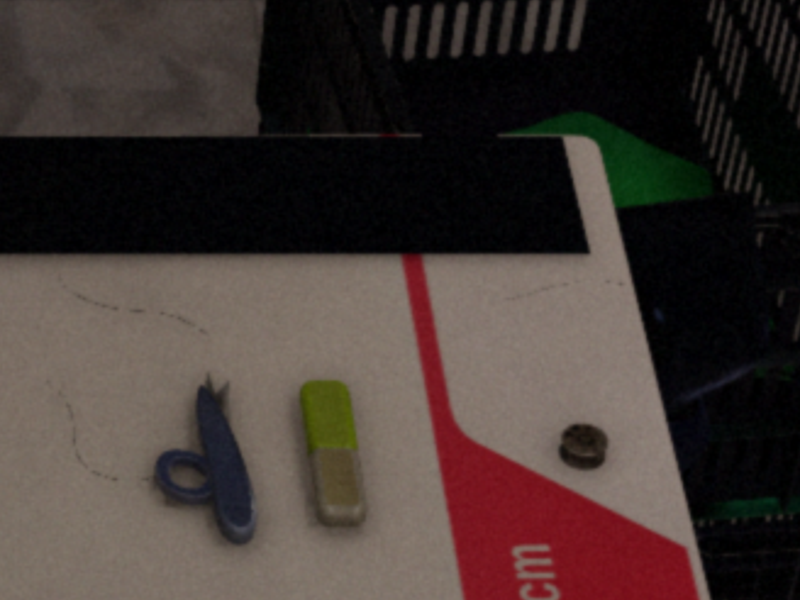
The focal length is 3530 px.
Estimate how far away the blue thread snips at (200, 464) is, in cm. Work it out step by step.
True span ≈ 4.9 cm
Endpoints: (154, 476), (241, 455)
Span in the image = √((241 - 154)² + (476 - 455)²) = 89 px
Depth = focal length · true span / span in the image = 3530 · 4.9 / 89 = 194.3 cm
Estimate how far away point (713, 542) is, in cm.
262.1
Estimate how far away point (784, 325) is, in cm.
248.6
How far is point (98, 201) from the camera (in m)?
2.06
